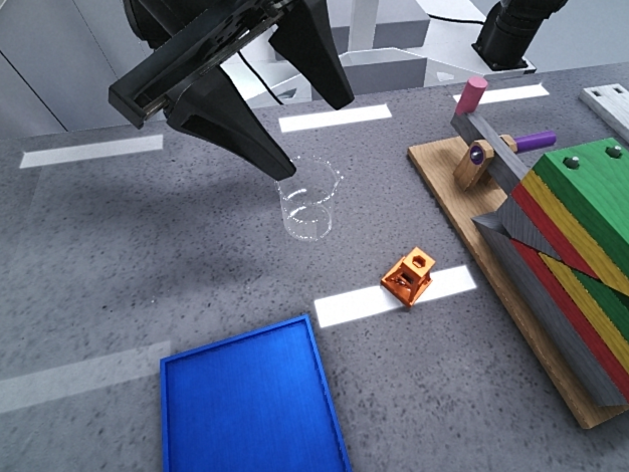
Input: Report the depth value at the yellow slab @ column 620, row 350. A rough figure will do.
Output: 18 centimetres.
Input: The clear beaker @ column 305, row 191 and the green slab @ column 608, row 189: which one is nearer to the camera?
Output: The green slab.
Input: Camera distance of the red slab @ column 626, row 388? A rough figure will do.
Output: 18 centimetres.
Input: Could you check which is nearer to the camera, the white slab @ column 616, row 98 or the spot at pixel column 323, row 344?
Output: The spot at pixel column 323, row 344.
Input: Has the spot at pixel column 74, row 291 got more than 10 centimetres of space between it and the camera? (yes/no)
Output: Yes.
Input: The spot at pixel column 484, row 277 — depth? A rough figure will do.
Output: 26 centimetres.
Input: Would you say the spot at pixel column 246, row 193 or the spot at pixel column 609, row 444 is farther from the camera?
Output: The spot at pixel column 246, row 193.
